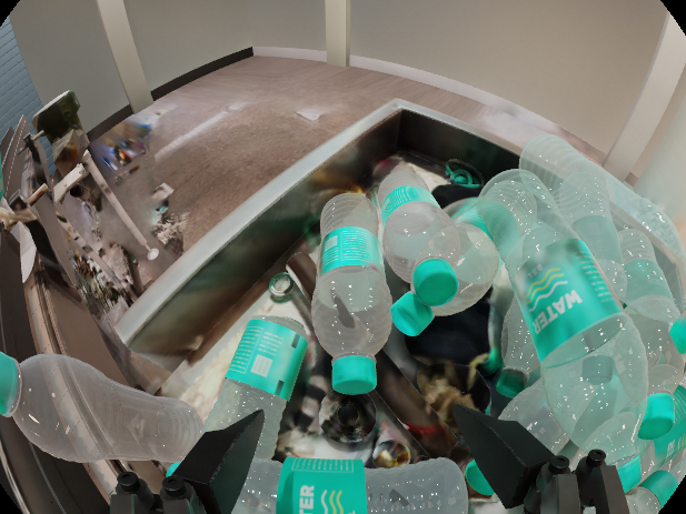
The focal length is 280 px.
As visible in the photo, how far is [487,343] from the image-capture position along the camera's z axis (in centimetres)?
23.6

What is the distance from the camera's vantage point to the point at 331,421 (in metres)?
0.219

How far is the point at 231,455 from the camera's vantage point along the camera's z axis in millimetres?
70

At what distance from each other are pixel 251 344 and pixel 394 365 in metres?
0.124

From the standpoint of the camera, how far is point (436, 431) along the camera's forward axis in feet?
0.643

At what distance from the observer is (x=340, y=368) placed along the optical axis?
17.6 cm

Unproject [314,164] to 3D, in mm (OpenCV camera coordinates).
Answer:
(-33, -104, 307)

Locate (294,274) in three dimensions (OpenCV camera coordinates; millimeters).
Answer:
(-51, 19, 294)

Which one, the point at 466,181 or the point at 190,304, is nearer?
the point at 190,304

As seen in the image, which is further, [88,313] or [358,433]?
[88,313]

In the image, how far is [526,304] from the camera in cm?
16.7

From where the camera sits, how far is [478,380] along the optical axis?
0.219 meters

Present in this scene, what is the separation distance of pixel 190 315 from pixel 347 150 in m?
0.264

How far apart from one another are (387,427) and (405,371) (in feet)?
0.192

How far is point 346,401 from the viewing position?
230 millimetres

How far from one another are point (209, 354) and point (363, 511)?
0.216m

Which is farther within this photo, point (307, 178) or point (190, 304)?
point (307, 178)
